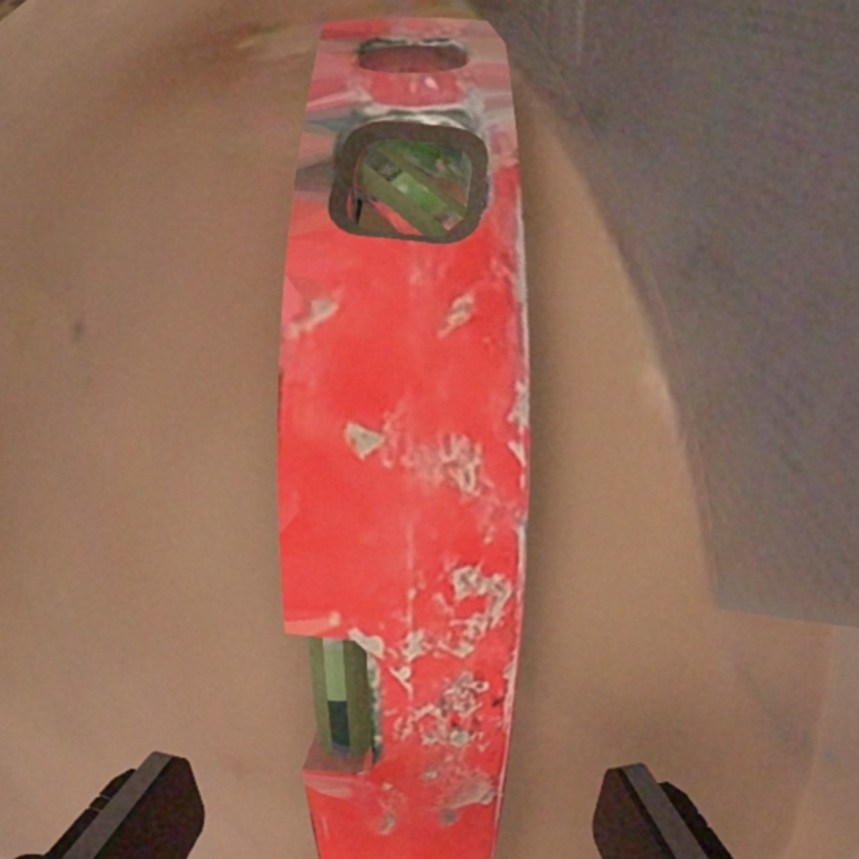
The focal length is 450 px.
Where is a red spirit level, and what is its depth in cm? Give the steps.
Position in the image: (448, 383)
Endpoints: (278, 500), (527, 500)
Size in the image = 527 − 278 = 249 px
Actual size ≈ 5.9 cm
Depth = focal length × actual size ÷ size in the image = 450 × 5.9 ÷ 249 = 10.7 cm
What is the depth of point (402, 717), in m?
0.11
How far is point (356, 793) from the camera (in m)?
0.11
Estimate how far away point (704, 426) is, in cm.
12.2
